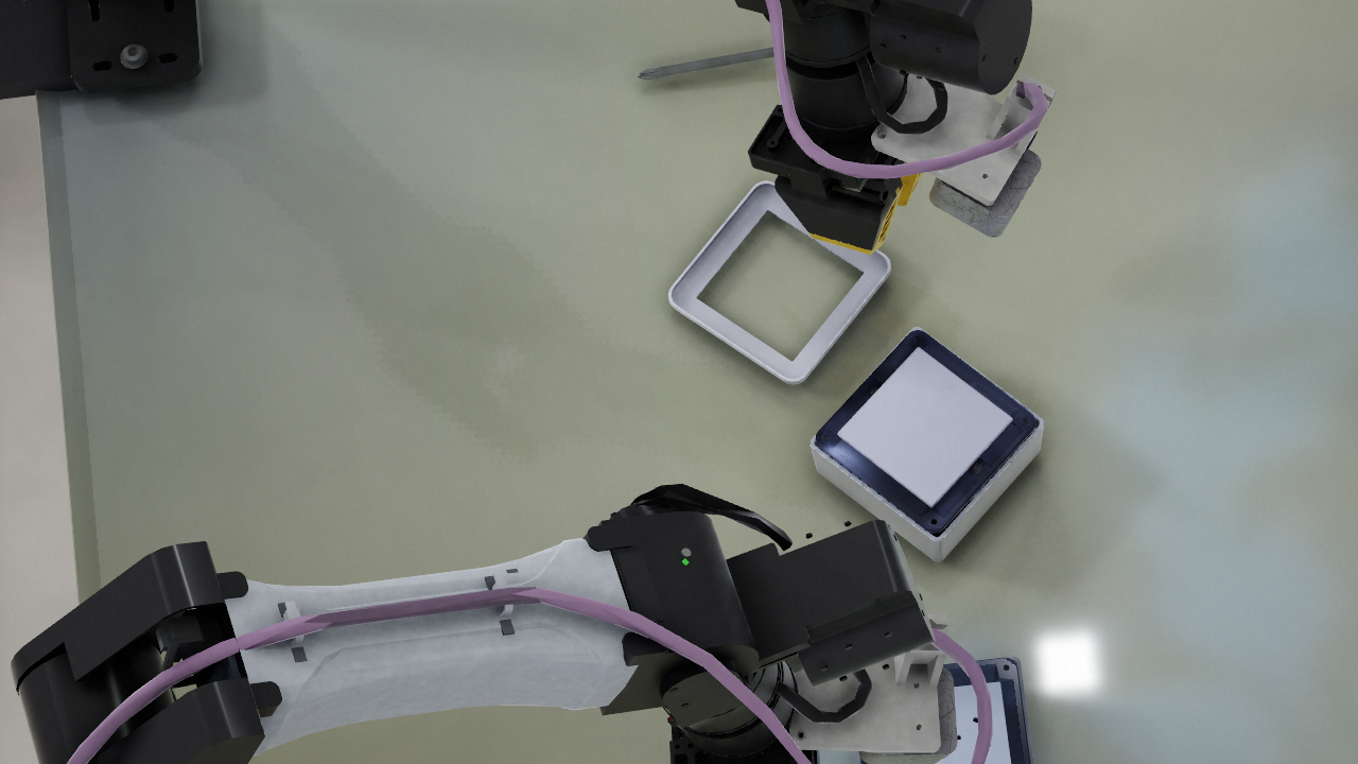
The white switch near x=895, y=441 is approximately 0.3 ft in width.
The camera's distance to the white switch near x=895, y=441 comes out to 8.3 ft.
